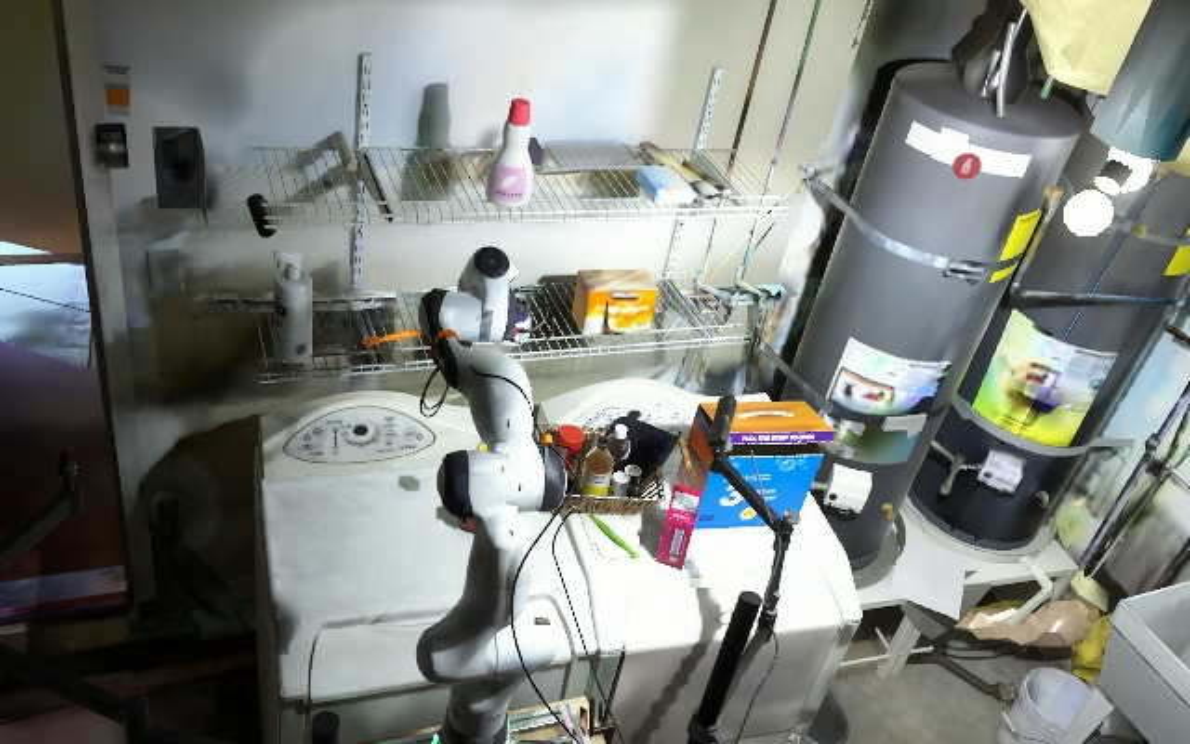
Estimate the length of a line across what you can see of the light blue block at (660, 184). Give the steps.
Physical span ≈ 11.8 cm
Opposite edges: (639, 184), (689, 184)
Span in pixels = 689 - 639 = 50 px
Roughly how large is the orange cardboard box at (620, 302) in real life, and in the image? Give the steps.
Physical span ≈ 21.0 cm
Opposite edges: (572, 302), (656, 302)
Span in pixels = 656 - 572 = 84 px
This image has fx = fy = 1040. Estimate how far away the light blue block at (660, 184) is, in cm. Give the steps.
Distance from the camera = focal length · physical span / span in pixels = 1040 · 11.8 / 50 = 245.4 cm
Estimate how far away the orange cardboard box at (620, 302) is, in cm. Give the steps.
Distance from the camera = focal length · physical span / span in pixels = 1040 · 21.0 / 84 = 260.0 cm
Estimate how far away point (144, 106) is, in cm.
215.9
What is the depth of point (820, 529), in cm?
263.2
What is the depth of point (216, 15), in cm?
210.1
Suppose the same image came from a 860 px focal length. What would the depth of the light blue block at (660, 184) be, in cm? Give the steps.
Distance from the camera = focal length · physical span / span in pixels = 860 · 11.8 / 50 = 203.0 cm
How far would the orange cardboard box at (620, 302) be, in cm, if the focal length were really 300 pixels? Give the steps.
Distance from the camera = focal length · physical span / span in pixels = 300 · 21.0 / 84 = 75.0 cm
